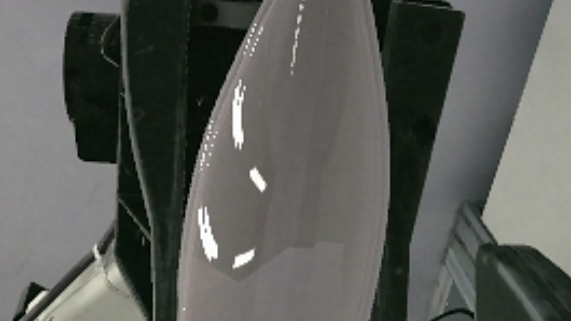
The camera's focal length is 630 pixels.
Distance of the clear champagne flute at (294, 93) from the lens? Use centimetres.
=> 14.2
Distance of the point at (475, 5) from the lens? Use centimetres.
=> 69.2
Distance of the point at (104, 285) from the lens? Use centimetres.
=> 38.4
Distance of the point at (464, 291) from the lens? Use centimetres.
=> 75.5
